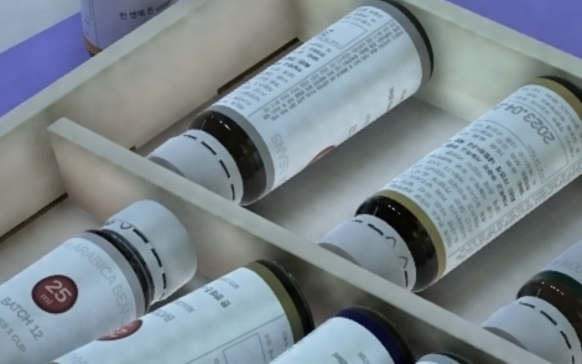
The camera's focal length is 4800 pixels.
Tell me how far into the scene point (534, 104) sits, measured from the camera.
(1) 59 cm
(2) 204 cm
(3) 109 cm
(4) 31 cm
(3) 109 cm

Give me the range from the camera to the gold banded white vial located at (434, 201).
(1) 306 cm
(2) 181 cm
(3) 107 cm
(3) 107 cm

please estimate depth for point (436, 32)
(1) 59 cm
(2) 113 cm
(2) 113 cm

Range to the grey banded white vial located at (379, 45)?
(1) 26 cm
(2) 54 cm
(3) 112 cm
(3) 112 cm

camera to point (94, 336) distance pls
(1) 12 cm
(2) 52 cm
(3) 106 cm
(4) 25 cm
(3) 106 cm

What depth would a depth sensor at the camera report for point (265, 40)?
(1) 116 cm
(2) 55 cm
(1) 116 cm

